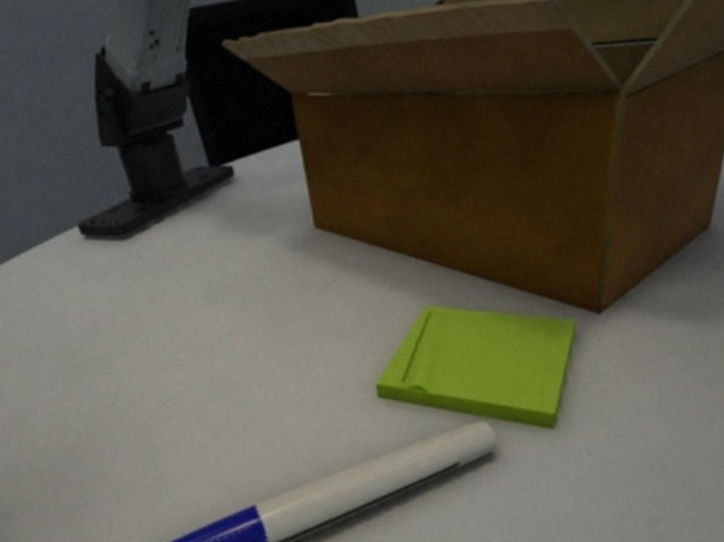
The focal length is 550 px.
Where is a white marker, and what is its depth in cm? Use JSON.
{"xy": [351, 495], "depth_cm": 19.5}
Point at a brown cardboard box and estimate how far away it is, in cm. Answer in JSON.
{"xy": [536, 166], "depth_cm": 28.2}
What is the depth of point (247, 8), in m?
1.220
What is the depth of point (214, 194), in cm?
63.8
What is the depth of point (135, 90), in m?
0.514
